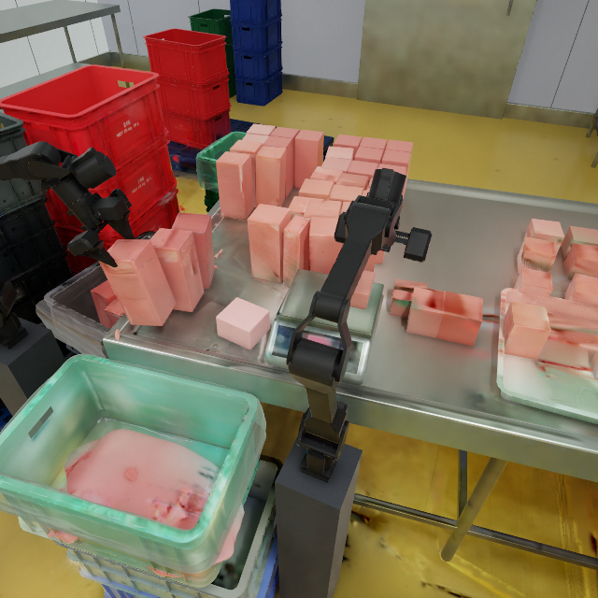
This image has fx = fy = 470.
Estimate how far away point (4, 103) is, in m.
1.628
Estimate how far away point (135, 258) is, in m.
1.028
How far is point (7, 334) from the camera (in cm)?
118.5
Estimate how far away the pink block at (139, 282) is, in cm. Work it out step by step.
Real size ~ 22.9 cm
Edges: (118, 239), (162, 326)
Size in the image = sqrt((162 - 118)**2 + (326 - 239)**2) = 97 px
Distance from the camera = focal length * real size / size in the image = 470 * 22.9 / 97 = 111.0 cm
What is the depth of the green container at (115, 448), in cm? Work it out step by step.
Real size ~ 55.4 cm
Edges: (14, 415), (245, 492)
Size in the image = sqrt((245 - 14)**2 + (492 - 415)**2) = 243 px
Distance from the camera = focal length * real size / size in the image = 470 * 55.4 / 243 = 107.2 cm
